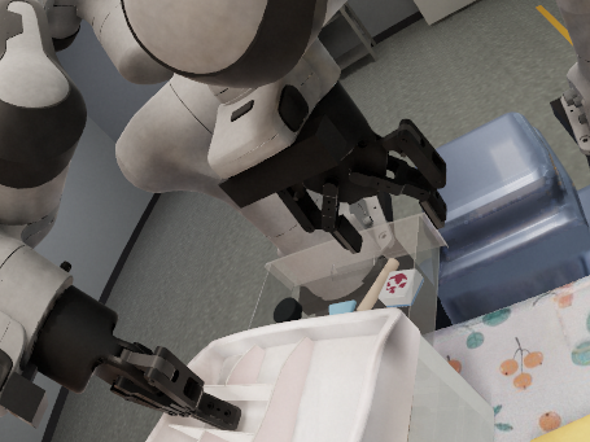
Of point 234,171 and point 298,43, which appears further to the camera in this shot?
point 234,171

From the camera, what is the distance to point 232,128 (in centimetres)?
26.7

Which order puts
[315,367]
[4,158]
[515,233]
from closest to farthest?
1. [4,158]
2. [315,367]
3. [515,233]

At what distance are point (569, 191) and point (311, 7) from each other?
1.879 ft

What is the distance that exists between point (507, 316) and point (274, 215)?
32.1 centimetres

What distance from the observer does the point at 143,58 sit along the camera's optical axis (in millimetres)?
503

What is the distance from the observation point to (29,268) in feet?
0.87

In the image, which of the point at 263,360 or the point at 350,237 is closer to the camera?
the point at 263,360

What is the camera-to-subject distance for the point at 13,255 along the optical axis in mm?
263

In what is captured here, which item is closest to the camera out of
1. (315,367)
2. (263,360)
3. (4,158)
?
(4,158)

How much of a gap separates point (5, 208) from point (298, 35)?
270 millimetres

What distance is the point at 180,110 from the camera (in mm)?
472

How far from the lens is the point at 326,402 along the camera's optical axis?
0.29m

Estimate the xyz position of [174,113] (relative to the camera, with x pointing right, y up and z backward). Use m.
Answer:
(-0.143, 0.125, -0.472)

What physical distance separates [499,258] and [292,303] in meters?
0.32

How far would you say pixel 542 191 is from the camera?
0.51 meters

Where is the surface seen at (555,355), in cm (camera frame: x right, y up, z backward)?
(27.0, -14.3, -36.6)

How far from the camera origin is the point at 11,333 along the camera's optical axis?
23.9cm

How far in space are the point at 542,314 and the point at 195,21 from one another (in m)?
0.45

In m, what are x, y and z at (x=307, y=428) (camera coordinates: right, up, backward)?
(0.007, -0.152, -0.284)

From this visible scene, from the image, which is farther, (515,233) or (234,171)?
(515,233)

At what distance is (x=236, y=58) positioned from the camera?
157 millimetres

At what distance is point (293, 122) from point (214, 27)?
0.11m
